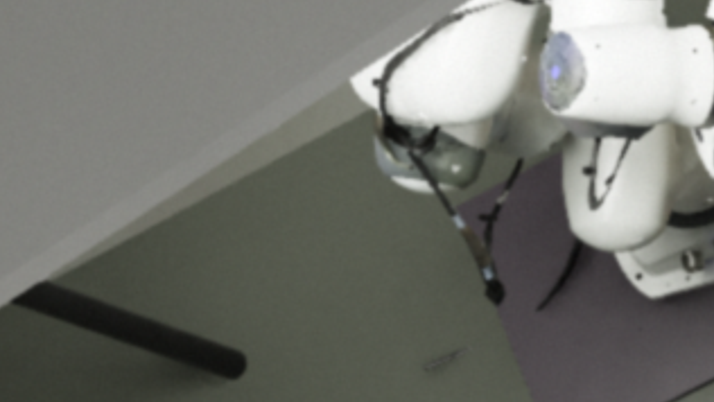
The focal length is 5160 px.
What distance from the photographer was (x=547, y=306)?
18.038 feet

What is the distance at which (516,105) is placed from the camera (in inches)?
194.50

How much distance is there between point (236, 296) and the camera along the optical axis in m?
5.673

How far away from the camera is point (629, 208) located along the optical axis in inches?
198.45

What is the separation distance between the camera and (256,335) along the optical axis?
18.548 ft

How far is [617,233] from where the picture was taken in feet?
16.567

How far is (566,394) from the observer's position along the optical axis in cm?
547.0

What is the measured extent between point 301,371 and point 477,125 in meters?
0.876

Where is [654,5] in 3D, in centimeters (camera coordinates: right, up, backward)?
(25.6, 16.8, -443.9)

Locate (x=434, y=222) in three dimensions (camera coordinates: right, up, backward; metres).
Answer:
(0.084, -0.023, -5.586)

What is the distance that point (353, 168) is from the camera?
564.0cm

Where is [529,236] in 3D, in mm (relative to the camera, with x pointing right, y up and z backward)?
(185, -38, -5522)

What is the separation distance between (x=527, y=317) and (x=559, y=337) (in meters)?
0.044

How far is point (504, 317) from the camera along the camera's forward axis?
5517 mm
